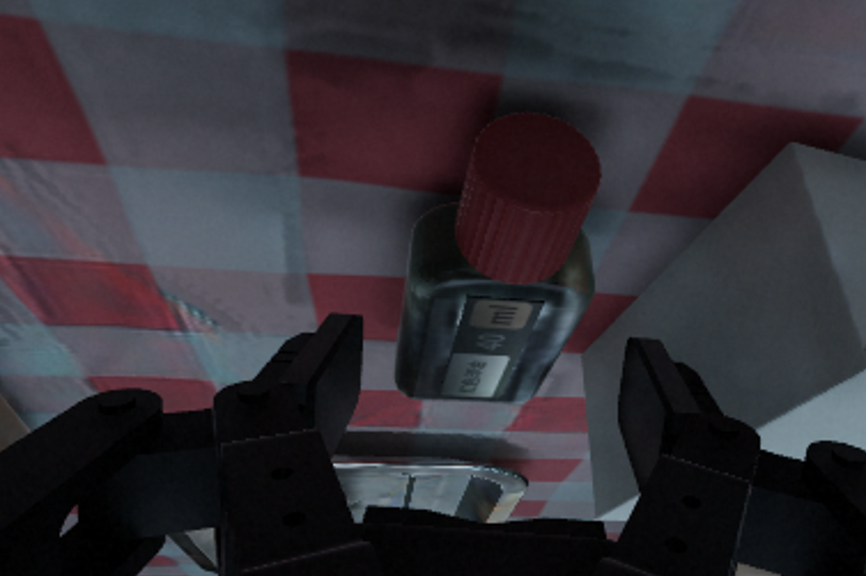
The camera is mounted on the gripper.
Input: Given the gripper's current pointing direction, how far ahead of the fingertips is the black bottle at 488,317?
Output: 0.4 inches forward.
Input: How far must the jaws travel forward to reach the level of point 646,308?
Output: About 1.8 inches along the axis.
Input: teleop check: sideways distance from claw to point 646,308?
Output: My estimate is 1.7 inches to the right.
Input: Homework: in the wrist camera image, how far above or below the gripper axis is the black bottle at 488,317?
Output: 0.3 inches up relative to the gripper axis.
